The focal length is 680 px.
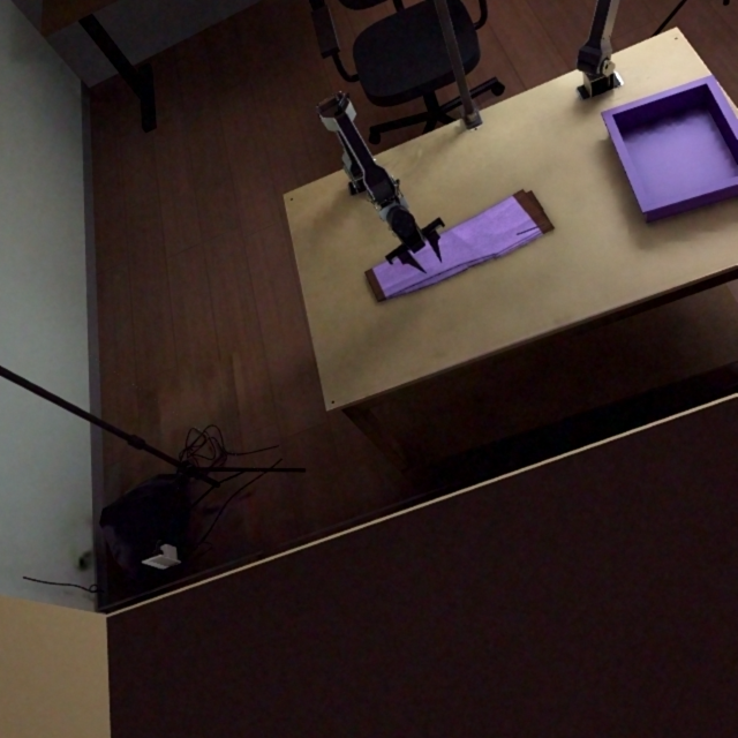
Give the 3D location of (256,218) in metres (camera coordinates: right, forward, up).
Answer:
(-0.531, 3.216, 0.711)

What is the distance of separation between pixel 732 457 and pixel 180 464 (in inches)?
70.28

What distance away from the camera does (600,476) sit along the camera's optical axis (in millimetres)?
2191

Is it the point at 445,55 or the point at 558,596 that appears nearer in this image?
the point at 558,596

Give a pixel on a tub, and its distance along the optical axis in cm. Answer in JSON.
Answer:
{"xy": [649, 140], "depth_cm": 175.2}

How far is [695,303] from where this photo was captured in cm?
213.4

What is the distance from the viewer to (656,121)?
5.805 feet

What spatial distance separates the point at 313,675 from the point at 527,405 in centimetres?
112.0

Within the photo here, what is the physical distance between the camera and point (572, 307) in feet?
5.33

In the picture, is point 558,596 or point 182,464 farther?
point 182,464

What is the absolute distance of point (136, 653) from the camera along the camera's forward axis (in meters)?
2.45

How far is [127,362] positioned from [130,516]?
0.88 meters

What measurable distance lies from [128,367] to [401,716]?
188.1 centimetres

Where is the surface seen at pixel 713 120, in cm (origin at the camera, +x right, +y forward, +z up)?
(86.8, 171.5, 62.7)

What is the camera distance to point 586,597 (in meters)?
2.05

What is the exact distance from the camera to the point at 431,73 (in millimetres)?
2556

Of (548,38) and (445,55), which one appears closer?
(445,55)

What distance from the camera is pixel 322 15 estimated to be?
2.57 m
